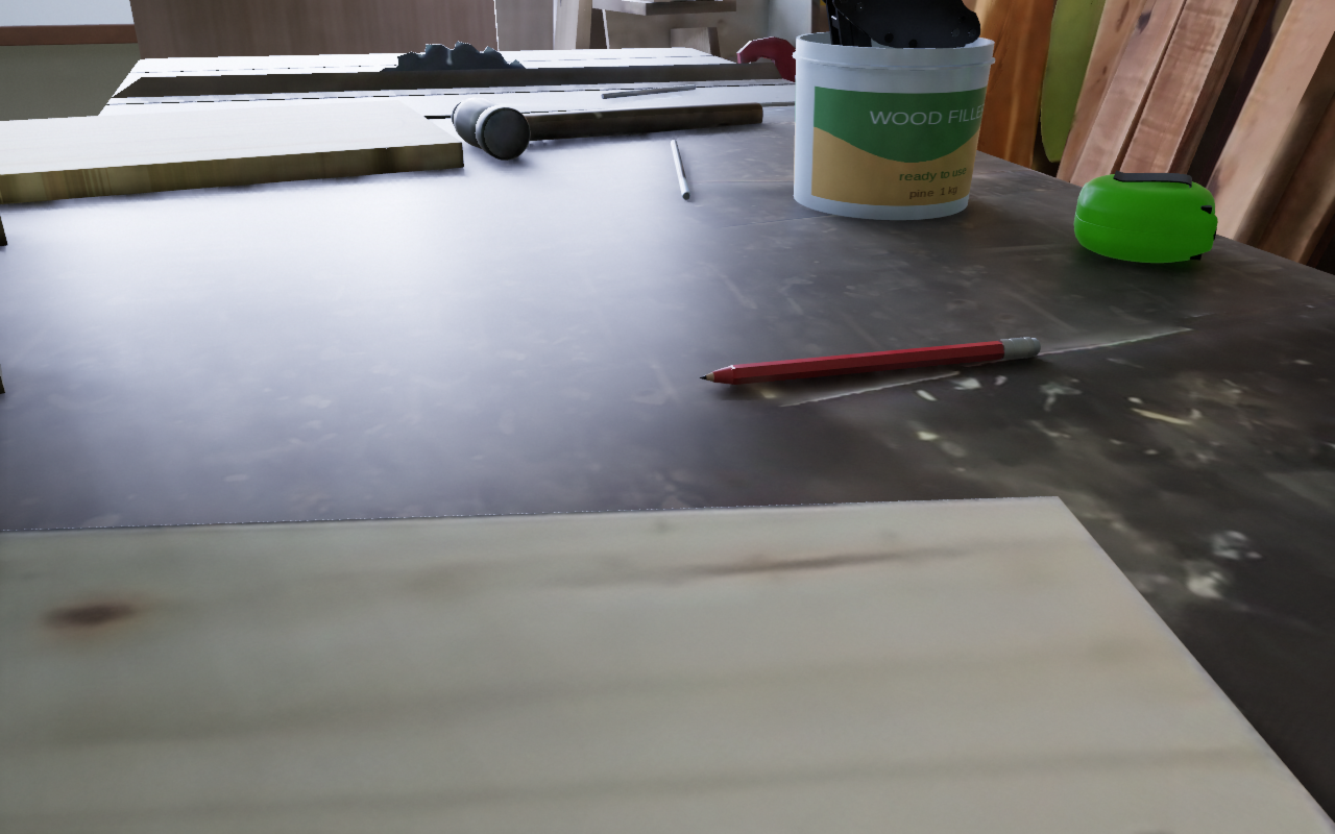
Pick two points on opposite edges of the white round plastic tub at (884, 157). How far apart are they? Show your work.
Real size ~ 10.1 cm
Edges: (794, 124), (979, 130)
Size in pixels = sqrt((979 - 794)**2 + (130 - 124)**2) = 185 px
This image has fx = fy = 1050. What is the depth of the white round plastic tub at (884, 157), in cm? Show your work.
Depth = focal length * real size / size in pixels = 1050 * 10.1 / 185 = 57.3 cm
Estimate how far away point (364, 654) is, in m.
0.20
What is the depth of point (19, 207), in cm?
59.2
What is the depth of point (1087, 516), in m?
0.28
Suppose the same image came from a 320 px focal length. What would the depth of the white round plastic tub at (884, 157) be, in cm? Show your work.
Depth = focal length * real size / size in pixels = 320 * 10.1 / 185 = 17.5 cm
